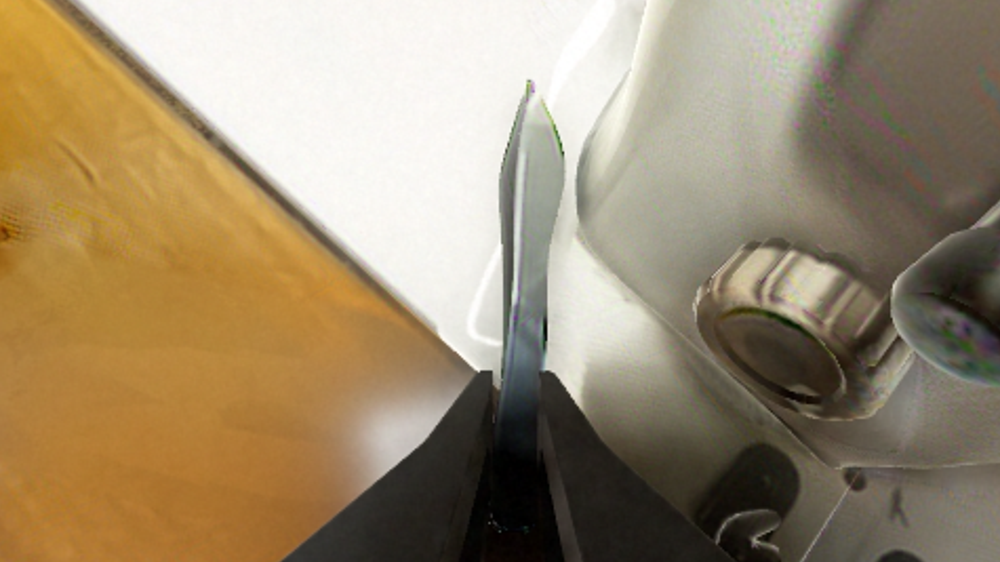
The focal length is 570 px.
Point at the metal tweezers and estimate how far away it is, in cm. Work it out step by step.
Pixel: (527, 348)
Edge pixels: (521, 532), (535, 84)
Apparent span = √((535 - 521)² + (532 - 84)²) = 448 px
True span ≈ 10.2 cm
Depth = focal length · true span / apparent span = 570 · 10.2 / 448 = 13.0 cm
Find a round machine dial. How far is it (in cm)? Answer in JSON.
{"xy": [788, 339], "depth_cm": 8.5}
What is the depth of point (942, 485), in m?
0.134
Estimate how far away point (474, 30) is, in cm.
15.1
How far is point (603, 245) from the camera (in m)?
0.133
